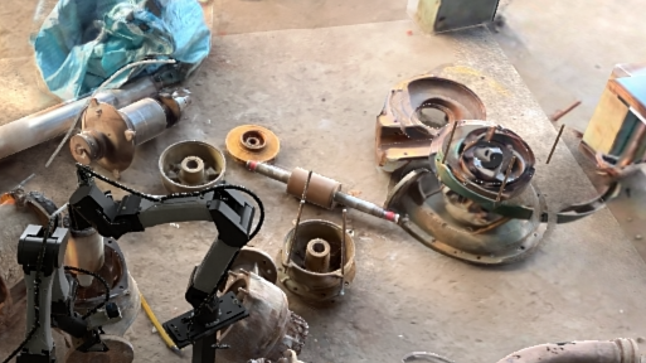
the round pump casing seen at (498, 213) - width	0.47m
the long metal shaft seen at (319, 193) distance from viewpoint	3.18m
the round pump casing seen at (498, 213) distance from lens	3.15m
